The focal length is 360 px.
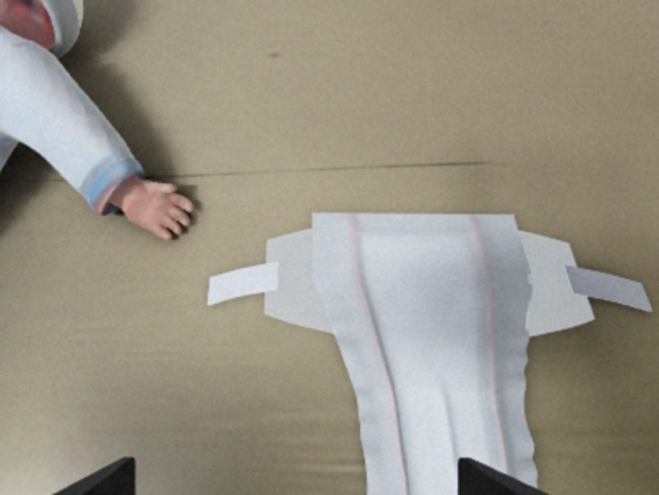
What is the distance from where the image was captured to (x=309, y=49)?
1.209 feet

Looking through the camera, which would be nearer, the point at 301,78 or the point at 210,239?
the point at 210,239

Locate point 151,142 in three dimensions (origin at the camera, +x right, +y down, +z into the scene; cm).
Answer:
(-16.8, -10.0, 31.4)

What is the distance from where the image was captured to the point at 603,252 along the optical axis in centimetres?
32.3

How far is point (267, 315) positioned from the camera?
0.278m

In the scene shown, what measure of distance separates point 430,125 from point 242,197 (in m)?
0.191

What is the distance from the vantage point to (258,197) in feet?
1.009

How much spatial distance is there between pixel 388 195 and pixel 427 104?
111 millimetres

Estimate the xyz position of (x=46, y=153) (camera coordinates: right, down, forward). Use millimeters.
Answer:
(-214, -71, 242)

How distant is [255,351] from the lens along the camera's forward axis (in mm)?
269

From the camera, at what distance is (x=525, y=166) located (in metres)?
0.343

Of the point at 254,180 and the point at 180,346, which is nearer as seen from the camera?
the point at 180,346

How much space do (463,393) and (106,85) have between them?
0.414 metres

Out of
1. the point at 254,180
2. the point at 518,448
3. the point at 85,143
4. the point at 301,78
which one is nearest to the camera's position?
the point at 85,143

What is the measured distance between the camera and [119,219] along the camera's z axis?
11.32 inches

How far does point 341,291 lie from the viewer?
0.286 meters

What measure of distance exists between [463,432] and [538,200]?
196mm
